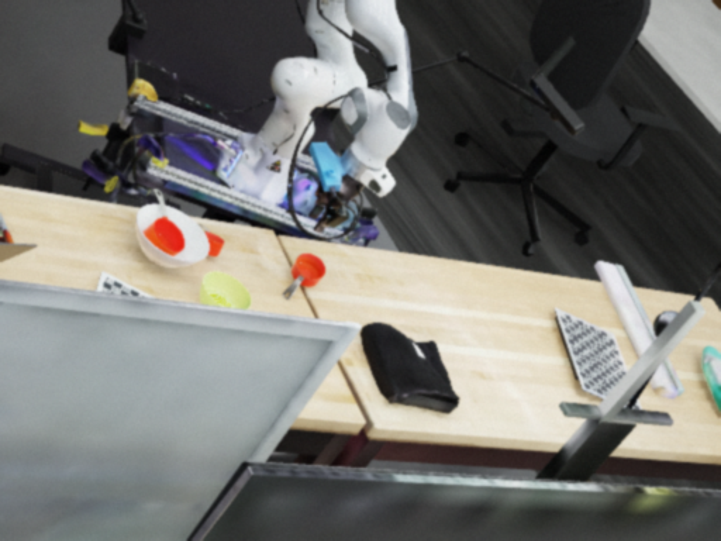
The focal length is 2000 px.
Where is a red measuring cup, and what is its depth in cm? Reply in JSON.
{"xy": [313, 272], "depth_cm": 458.1}
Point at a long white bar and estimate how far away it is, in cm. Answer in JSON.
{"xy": [625, 314], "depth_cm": 520.6}
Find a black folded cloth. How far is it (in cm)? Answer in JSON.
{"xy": [399, 367], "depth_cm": 443.0}
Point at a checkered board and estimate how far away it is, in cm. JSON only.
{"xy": [599, 371], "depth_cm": 493.0}
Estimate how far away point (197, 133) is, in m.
4.867
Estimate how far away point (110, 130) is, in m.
4.836
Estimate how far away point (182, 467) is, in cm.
388.4
